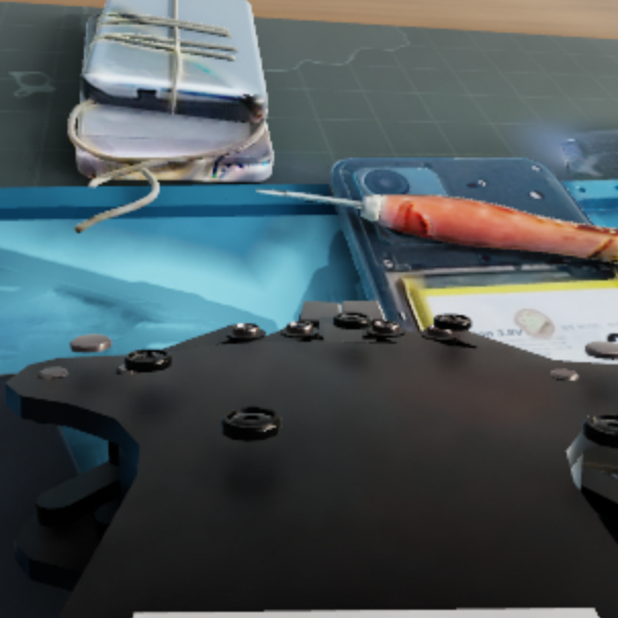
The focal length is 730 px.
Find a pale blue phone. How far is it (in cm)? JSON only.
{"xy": [187, 54], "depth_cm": 25.8}
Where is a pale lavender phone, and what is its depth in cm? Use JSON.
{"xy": [185, 158], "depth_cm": 22.0}
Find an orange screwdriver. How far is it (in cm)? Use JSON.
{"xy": [457, 219], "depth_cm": 19.2}
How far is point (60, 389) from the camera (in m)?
0.093
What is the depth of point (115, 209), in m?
0.198
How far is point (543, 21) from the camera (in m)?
0.404
